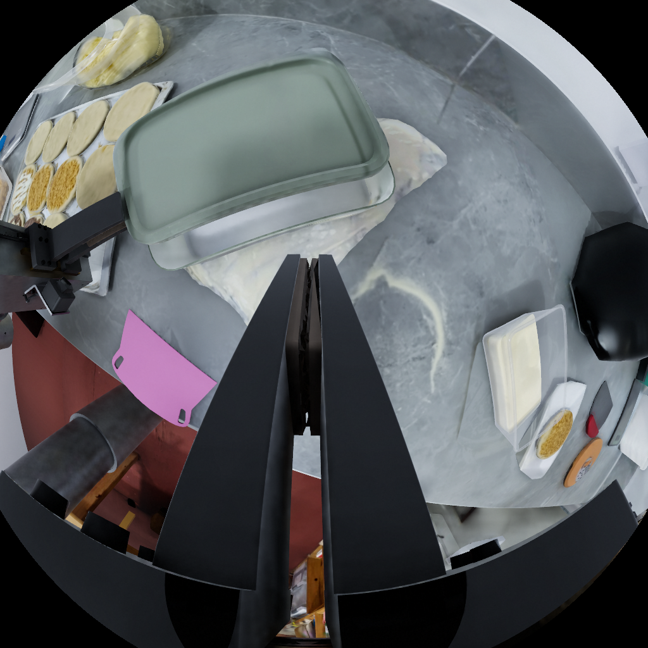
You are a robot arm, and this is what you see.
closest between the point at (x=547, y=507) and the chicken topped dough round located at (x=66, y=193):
the chicken topped dough round located at (x=66, y=193)
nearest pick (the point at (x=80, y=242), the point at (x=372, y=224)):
the point at (x=80, y=242)
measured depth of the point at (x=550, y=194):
0.251m
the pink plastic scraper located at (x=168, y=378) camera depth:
0.271m
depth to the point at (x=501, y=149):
0.239m
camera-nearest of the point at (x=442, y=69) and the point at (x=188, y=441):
the point at (x=442, y=69)
